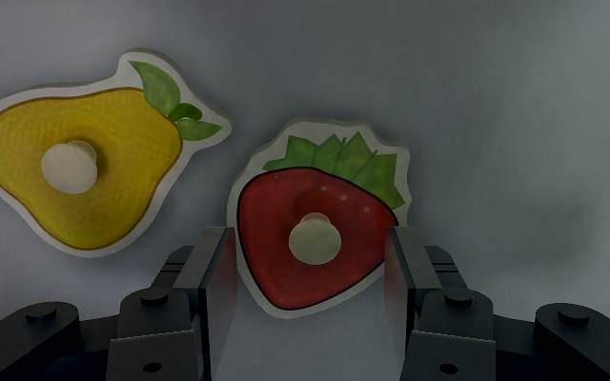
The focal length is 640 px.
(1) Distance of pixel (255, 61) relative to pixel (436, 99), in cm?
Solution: 4
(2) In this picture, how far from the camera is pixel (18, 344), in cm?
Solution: 10
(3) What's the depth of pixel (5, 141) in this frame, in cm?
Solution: 16
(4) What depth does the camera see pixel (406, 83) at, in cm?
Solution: 15
